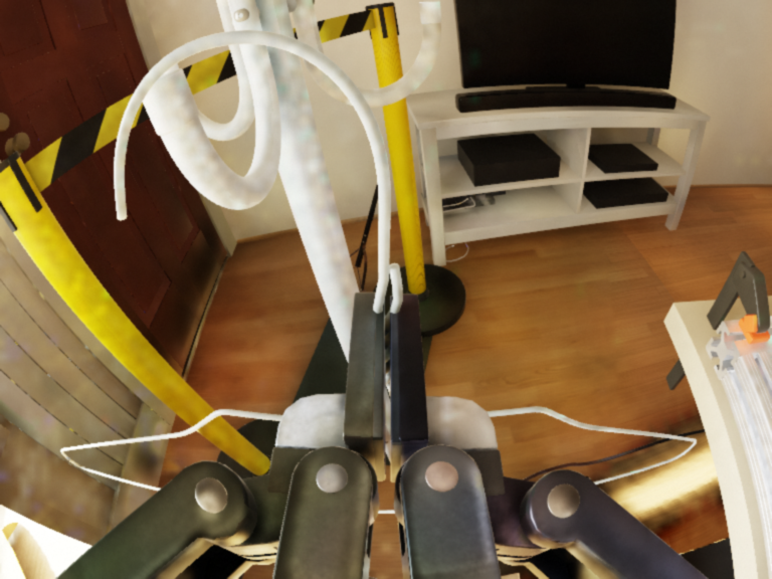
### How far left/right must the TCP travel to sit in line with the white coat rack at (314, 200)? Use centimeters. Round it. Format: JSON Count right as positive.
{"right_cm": -6}

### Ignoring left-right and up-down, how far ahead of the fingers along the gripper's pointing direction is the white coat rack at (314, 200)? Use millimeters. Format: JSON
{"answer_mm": 200}

